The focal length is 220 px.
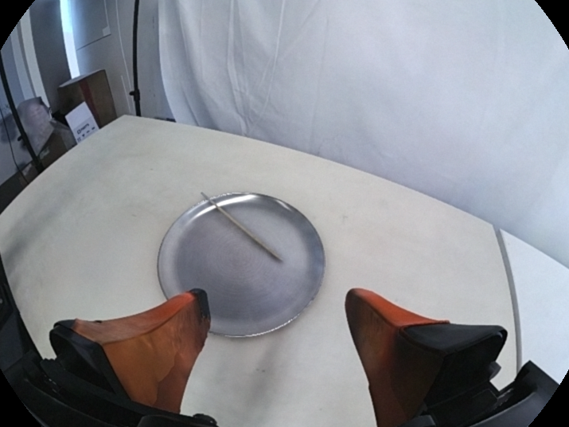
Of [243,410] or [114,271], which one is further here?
[114,271]

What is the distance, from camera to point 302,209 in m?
0.422

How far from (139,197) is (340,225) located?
0.412m

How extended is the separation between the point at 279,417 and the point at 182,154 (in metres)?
0.572

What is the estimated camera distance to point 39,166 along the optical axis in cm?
57.1

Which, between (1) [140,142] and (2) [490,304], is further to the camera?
(1) [140,142]

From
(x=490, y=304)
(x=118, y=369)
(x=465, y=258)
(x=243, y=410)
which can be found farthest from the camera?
(x=465, y=258)

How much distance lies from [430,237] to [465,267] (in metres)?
0.105

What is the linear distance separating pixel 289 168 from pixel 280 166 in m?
0.022

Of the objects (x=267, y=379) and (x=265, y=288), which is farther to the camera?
(x=265, y=288)

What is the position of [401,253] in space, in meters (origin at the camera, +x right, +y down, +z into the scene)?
(0.212, 0.074, 0.366)

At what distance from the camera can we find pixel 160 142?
0.561 metres

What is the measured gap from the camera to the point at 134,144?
554 mm

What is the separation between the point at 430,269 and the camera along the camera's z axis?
1.129 feet

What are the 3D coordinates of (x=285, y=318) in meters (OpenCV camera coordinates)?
(0.001, 0.137, 0.273)

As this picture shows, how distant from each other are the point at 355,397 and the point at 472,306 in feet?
0.909

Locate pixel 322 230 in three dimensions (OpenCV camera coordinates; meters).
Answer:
(0.067, 0.030, 0.391)

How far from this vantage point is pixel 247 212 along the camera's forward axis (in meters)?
0.405

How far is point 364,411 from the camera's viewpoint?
191 mm

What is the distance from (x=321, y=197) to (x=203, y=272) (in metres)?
0.267

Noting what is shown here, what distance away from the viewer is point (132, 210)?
0.381m

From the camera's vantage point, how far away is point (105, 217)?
360 mm

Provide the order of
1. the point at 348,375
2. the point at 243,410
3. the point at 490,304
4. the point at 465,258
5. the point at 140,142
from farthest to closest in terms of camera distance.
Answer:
the point at 140,142 → the point at 465,258 → the point at 490,304 → the point at 348,375 → the point at 243,410
